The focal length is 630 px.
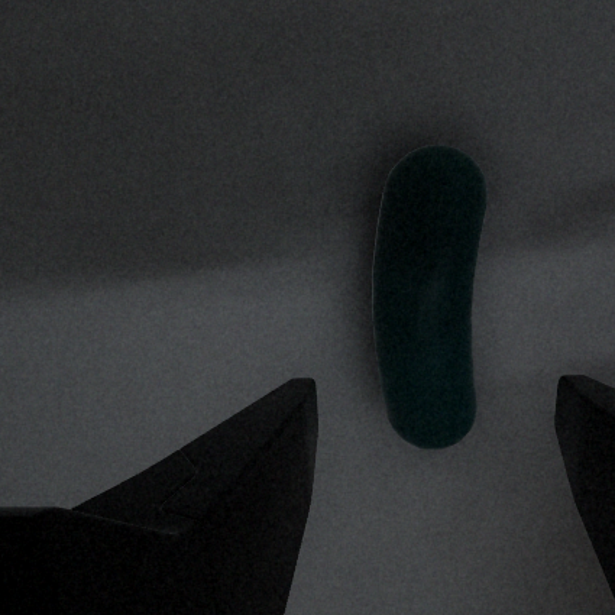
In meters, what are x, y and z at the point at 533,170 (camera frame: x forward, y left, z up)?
(0.149, -0.055, 0.033)

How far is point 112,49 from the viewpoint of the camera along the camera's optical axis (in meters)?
0.14

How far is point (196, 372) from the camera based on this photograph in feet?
0.56

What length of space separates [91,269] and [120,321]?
0.049 ft

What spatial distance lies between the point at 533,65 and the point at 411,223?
48 mm

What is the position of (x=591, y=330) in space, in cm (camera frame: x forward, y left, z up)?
(16.4, -7.6, -0.6)

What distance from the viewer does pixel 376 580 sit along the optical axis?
0.20 meters

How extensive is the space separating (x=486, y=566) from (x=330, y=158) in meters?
0.14

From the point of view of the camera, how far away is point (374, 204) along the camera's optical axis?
15.3 centimetres

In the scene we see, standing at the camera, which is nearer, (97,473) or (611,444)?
(611,444)

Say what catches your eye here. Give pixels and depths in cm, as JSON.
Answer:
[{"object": "green toy cucumber", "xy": [417, 278], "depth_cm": 13.2}]

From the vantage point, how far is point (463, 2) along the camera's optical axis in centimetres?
13.6

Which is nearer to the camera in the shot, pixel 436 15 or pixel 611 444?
pixel 611 444

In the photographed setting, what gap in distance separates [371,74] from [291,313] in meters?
0.06

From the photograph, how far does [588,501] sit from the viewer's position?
90 mm

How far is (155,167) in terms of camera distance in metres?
0.15

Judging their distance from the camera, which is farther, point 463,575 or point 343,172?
point 463,575

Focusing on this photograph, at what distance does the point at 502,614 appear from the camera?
0.662 ft
